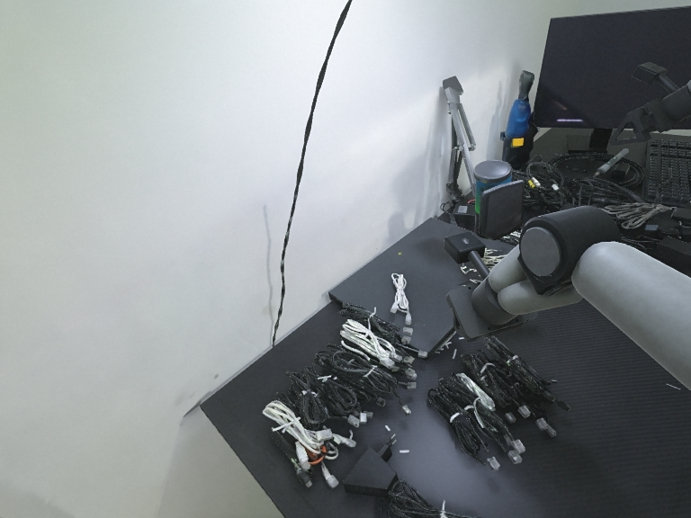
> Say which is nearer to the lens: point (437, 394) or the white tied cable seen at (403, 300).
point (437, 394)
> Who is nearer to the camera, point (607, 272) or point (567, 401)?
point (607, 272)
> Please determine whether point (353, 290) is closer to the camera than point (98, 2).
nope
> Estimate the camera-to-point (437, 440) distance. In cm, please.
50.2
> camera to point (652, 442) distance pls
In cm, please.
46.9
